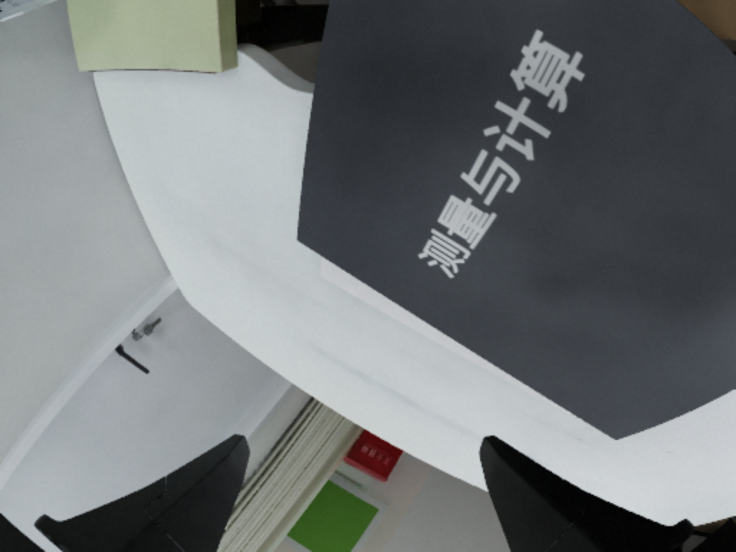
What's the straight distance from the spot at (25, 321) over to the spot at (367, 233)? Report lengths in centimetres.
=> 65.6 cm
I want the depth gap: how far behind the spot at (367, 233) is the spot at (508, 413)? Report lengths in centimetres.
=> 11.3 cm
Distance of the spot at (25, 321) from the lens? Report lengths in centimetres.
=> 34.1 cm
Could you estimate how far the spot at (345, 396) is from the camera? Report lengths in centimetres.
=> 48.1 cm
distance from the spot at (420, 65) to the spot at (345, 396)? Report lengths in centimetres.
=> 47.1 cm
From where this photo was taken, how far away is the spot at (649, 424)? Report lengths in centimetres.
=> 12.9 cm
